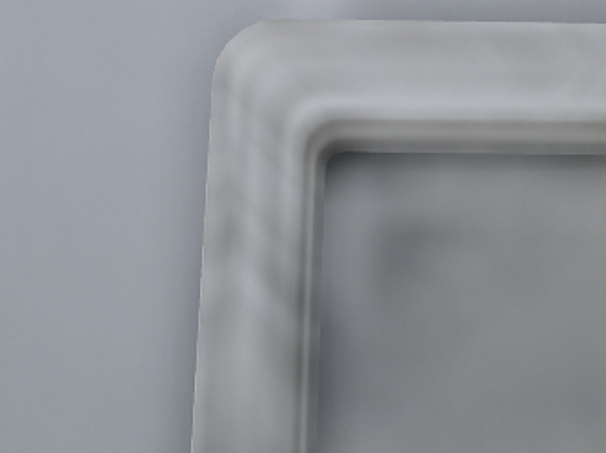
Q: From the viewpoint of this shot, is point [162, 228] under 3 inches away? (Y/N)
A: N.
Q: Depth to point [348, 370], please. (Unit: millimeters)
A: Roughly 116 millimeters.
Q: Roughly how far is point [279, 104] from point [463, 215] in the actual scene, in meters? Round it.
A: Close to 0.03 meters.
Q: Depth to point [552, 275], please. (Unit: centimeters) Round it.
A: Looks like 12 centimeters.
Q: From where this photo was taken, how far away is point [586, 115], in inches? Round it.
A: Looks like 4 inches.
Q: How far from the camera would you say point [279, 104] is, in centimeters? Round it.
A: The camera is 12 centimeters from point [279, 104].
